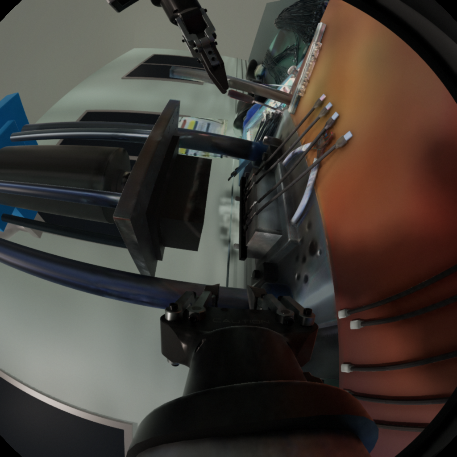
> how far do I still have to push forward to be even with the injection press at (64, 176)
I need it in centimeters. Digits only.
4.9
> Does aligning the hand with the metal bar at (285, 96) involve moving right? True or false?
true
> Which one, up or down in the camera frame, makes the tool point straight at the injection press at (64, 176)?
up
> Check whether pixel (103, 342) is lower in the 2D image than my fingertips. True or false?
true
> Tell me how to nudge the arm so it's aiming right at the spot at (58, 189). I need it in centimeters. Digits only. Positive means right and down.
[-25.5, -12.2]
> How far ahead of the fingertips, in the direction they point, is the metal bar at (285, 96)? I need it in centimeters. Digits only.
12.7
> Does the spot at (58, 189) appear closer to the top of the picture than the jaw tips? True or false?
true
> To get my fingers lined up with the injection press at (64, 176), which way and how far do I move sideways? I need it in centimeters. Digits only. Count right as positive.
-27.7
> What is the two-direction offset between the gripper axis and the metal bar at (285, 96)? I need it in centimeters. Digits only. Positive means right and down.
[10.8, -32.2]
